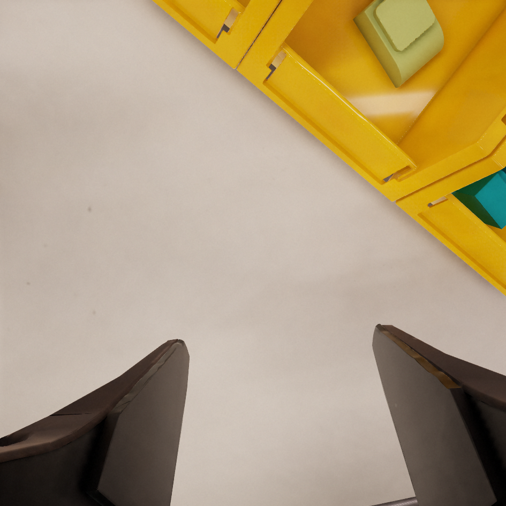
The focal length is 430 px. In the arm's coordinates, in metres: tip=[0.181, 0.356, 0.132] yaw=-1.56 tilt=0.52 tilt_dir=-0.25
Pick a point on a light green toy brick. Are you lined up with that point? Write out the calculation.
Light green toy brick: pixel (410, 32)
Where the gripper would land: (241, 230)
Error right in the picture ≈ 0.103 m
Error up in the picture ≈ 0.106 m
Picture right, in the arm's axes = (cos(yaw), sin(yaw)) = (cos(-1.56), sin(-1.56)) = (0.011, -1.000)
Picture up, in the arm's axes = (-sin(yaw), cos(yaw)) = (1.000, 0.011)
Move = error right * picture right + error up * picture up = 0.103 * (0.011, -1.000) + 0.106 * (1.000, 0.011) = (0.107, -0.102) m
Goal = tip + move = (0.181, 0.356) + (0.107, -0.102) = (0.288, 0.254) m
Distance to move = sqrt(0.107^2 + (-0.102)^2) = 0.148 m
Lined up (within 0.02 m)? 0.148 >= 0.02, so no
